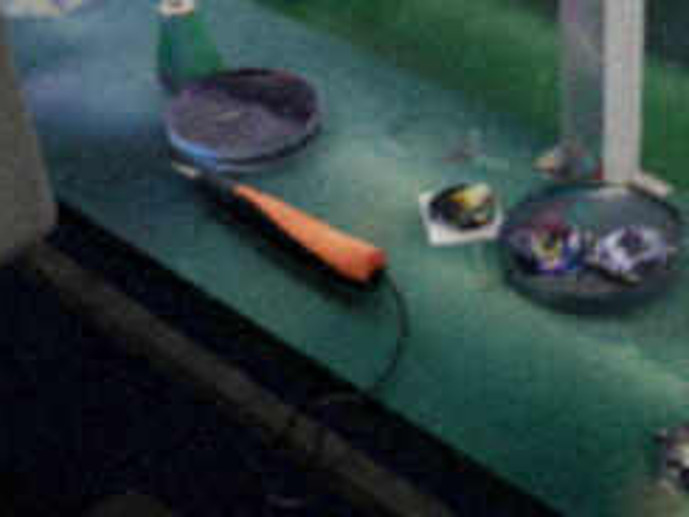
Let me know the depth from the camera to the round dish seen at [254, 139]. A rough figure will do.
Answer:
1.2 meters
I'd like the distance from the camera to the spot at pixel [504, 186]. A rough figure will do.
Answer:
1.2 meters
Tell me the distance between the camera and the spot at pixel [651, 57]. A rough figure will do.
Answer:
1.3 meters
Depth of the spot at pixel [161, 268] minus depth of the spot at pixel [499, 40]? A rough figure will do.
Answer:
-0.2 meters
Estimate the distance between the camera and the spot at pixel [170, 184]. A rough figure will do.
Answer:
1.2 meters
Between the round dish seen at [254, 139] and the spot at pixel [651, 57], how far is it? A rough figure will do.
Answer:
0.4 meters
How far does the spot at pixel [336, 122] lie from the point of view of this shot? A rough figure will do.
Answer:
1.3 meters
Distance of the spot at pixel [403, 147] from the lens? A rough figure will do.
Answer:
1.2 meters
